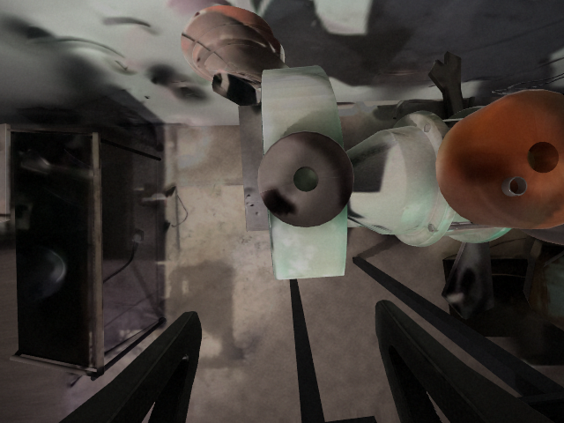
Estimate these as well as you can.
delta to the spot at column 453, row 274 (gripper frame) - right: 28cm, down: 19cm, forward: 22cm
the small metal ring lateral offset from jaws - right: 15cm
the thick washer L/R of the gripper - right
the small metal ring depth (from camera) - 15cm
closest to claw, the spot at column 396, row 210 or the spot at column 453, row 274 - the spot at column 396, row 210
